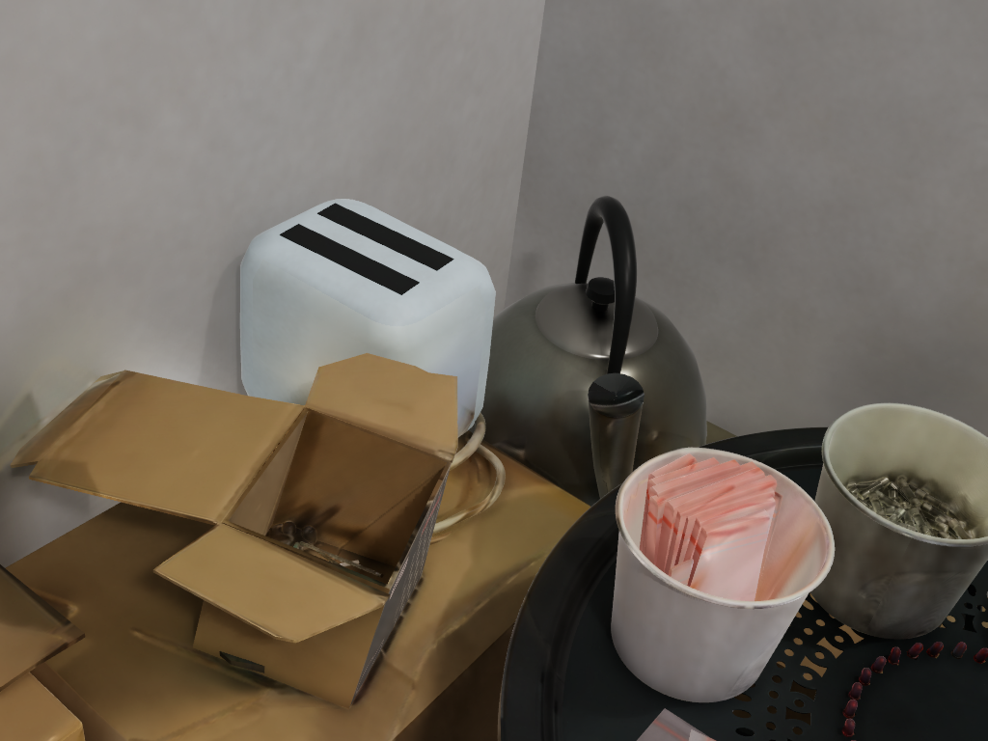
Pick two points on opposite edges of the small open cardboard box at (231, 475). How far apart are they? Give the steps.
Physical size: about 24.4 cm
Opposite edges: (63, 410), (427, 552)
Apparent size = sqrt((427 - 63)^2 + (552 - 410)^2) = 391 px
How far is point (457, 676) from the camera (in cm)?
75.4
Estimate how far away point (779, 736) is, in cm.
60.3
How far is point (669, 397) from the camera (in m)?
0.99
